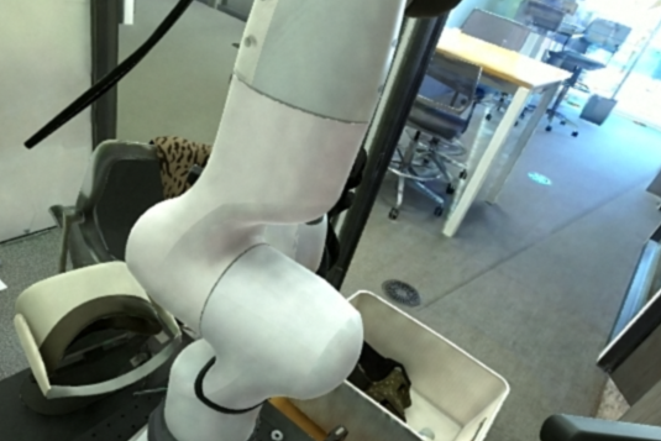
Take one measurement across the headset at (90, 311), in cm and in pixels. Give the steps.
Physical span ~ 16.9 cm
Opposite edges: (74, 270), (121, 387)
Apparent span = sqrt((121 - 74)**2 + (387 - 270)**2) = 126 px
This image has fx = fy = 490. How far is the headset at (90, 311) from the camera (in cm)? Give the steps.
Distance from the camera = focal length * physical span / apparent span = 490 * 16.9 / 126 = 65.7 cm
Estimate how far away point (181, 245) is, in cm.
42.0
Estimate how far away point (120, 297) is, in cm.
67.8
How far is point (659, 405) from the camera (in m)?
1.012
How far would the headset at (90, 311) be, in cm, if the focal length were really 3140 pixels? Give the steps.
Distance from the camera = focal length * physical span / apparent span = 3140 * 16.9 / 126 = 421.2 cm
